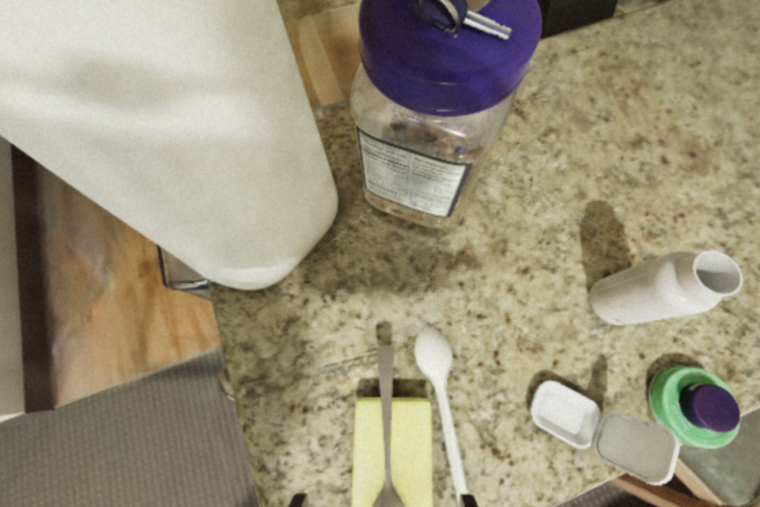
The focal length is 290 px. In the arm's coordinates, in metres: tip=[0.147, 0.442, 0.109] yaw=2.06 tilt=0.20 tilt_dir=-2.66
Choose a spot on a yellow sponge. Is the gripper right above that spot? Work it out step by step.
Yellow sponge: at (411, 426)
Going straight down, the gripper lands at: (387, 441)
Offset right in the picture ≈ 0.021 m
Offset up in the picture ≈ 0.012 m
Picture right, in the arm's axes = (cos(yaw), sin(yaw)) = (cos(2.06), sin(2.06)) = (-0.470, 0.883)
Picture up, in the arm's axes = (-sin(yaw), cos(yaw)) = (-0.883, -0.470)
Move = offset right · picture right + offset up · picture up = 0.021 · (-0.470, 0.883) + 0.012 · (-0.883, -0.470) = (-0.020, 0.013) m
New position = tip + move = (0.147, 0.442) + (-0.020, 0.013) = (0.127, 0.455) m
Distance to move = √((-0.020)² + 0.013²) = 0.024 m
Lined up (within 0.02 m)? 0.024 ≥ 0.02, so no
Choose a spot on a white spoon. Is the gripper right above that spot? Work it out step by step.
White spoon: at (432, 342)
Going straight down, the gripper lands at: (387, 441)
Offset right in the picture ≈ 0.044 m
Offset up in the picture ≈ 0.085 m
Picture right, in the arm's axes = (cos(yaw), sin(yaw)) = (cos(2.06), sin(2.06)) = (-0.470, 0.883)
Picture up, in the arm's axes = (-sin(yaw), cos(yaw)) = (-0.883, -0.470)
Move = offset right · picture right + offset up · picture up = 0.044 · (-0.470, 0.883) + 0.085 · (-0.883, -0.470) = (-0.096, -0.001) m
New position = tip + move = (0.147, 0.442) + (-0.096, -0.001) = (0.051, 0.441) m
Distance to move = √((-0.096)² + (-0.001)²) = 0.096 m
Lined up (within 0.02 m)? 0.096 ≥ 0.02, so no
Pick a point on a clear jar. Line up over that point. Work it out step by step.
Clear jar: at (440, 157)
Going straight down, the gripper lands at: (387, 441)
Offset right in the picture ≈ 0.039 m
Offset up in the picture ≈ 0.213 m
Picture right, in the arm's axes = (cos(yaw), sin(yaw)) = (cos(2.06), sin(2.06)) = (-0.470, 0.883)
Picture up, in the arm's axes = (-sin(yaw), cos(yaw)) = (-0.883, -0.470)
Move = offset right · picture right + offset up · picture up = 0.039 · (-0.470, 0.883) + 0.213 · (-0.883, -0.470) = (-0.206, -0.066) m
New position = tip + move = (0.147, 0.442) + (-0.206, -0.066) = (-0.059, 0.376) m
Distance to move = √((-0.206)² + (-0.066)²) = 0.216 m
Lined up before moving (within 0.02 m)? 0.216 ≥ 0.02, so no
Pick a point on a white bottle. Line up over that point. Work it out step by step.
White bottle: at (667, 275)
Going straight down, the gripper lands at: (387, 441)
Offset right in the picture ≈ 0.215 m
Offset up in the picture ≈ 0.131 m
Picture right, in the arm's axes = (cos(yaw), sin(yaw)) = (cos(2.06), sin(2.06)) = (-0.470, 0.883)
Picture up, in the arm's axes = (-sin(yaw), cos(yaw)) = (-0.883, -0.470)
Move = offset right · picture right + offset up · picture up = 0.215 · (-0.470, 0.883) + 0.131 · (-0.883, -0.470) = (-0.217, 0.128) m
New position = tip + move = (0.147, 0.442) + (-0.217, 0.128) = (-0.070, 0.570) m
Distance to move = √((-0.217)² + 0.128²) = 0.252 m
Lined up before moving (within 0.02 m)? 0.252 ≥ 0.02, so no
